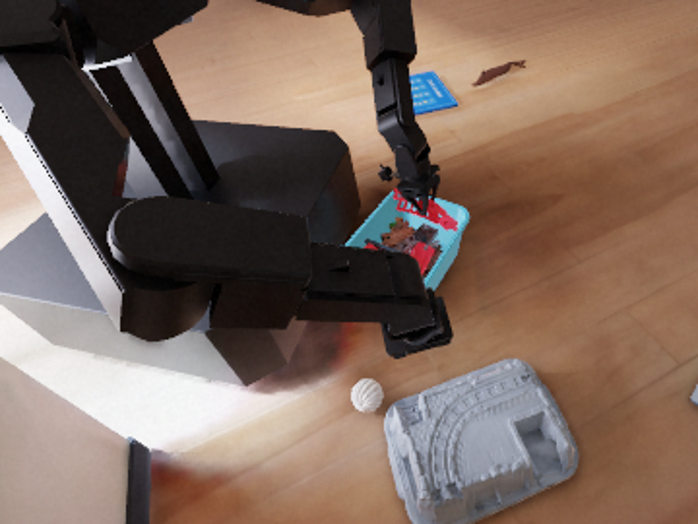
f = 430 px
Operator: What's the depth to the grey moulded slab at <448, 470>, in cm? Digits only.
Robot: 72.9
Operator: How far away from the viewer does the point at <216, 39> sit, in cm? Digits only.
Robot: 232.4
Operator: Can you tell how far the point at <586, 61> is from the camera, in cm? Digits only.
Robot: 162.2
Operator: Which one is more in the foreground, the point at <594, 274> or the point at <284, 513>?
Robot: point at <284, 513>
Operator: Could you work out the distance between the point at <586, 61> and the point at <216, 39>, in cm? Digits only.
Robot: 190.1
